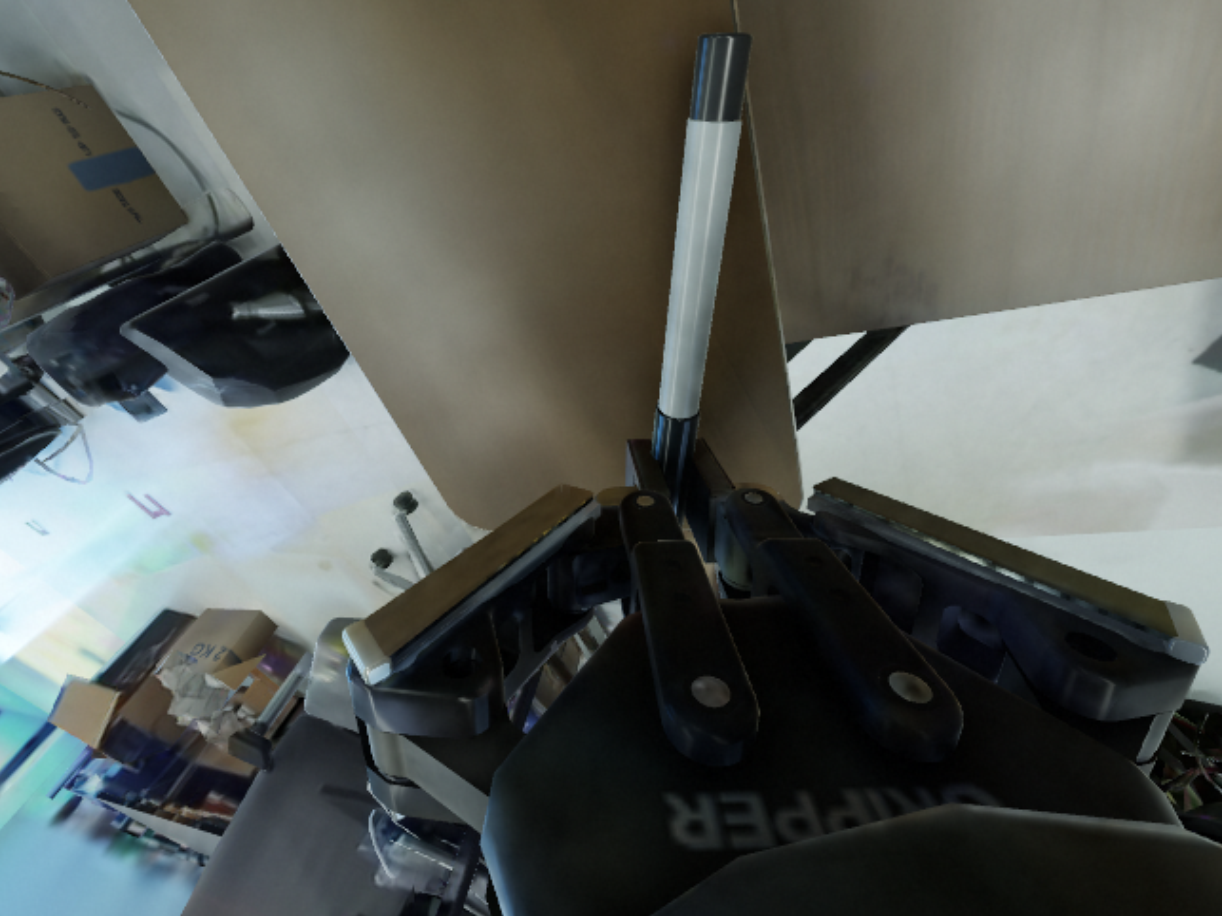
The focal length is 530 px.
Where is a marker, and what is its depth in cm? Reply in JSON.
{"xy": [694, 276], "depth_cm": 11.9}
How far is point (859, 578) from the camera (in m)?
0.125
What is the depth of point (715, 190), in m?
0.109
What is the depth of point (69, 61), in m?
1.097
